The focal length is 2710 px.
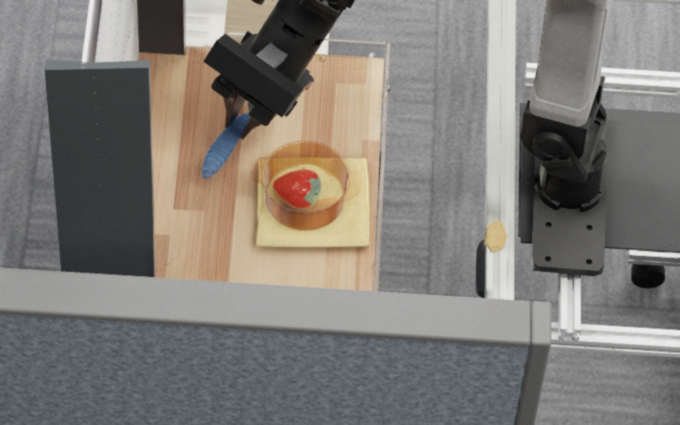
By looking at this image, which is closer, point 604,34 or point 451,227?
point 604,34

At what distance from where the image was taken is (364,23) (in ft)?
11.691

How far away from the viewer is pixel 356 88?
275.7 cm

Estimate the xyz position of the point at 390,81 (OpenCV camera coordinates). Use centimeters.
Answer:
(6.6, -17.1, 351.2)

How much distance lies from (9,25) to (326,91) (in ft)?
2.944

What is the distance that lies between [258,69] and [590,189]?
1.185 ft

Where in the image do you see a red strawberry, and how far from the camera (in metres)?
[305, 196], 2.632 metres

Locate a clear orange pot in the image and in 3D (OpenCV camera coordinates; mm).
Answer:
(300, 219), at (-38, 6, 2626)

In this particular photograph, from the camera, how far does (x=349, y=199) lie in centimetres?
266.9

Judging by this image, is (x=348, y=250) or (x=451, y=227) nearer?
(x=348, y=250)

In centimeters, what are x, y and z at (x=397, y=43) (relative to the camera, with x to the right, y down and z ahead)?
(7.5, -22.1, 354.7)

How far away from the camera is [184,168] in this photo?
8.836ft

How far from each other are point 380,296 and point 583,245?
357mm

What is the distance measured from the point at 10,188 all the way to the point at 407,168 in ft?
1.647

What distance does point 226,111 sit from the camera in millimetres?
2647

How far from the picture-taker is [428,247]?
3370 millimetres

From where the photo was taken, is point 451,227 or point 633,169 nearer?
point 633,169

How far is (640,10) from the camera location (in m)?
3.595

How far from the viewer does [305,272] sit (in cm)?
263.0
